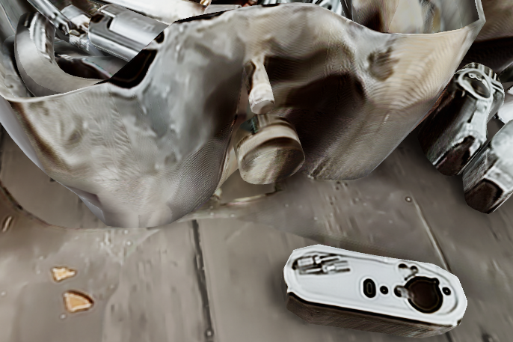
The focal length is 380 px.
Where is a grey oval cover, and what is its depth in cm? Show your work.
Pixel: (384, 281)
Edges: (281, 279), (466, 305)
Size in the image = sqrt((466 - 281)^2 + (305 - 279)^2) = 187 px
Real size: about 13.1 cm
Depth = focal length * real size / size in the image = 380 * 13.1 / 187 = 26.6 cm
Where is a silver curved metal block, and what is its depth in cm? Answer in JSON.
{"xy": [489, 179], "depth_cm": 31.8}
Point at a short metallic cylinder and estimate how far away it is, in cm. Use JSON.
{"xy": [117, 27], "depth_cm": 29.3}
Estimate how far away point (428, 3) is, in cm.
31.0
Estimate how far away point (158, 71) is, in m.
0.221
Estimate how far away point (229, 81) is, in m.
0.255
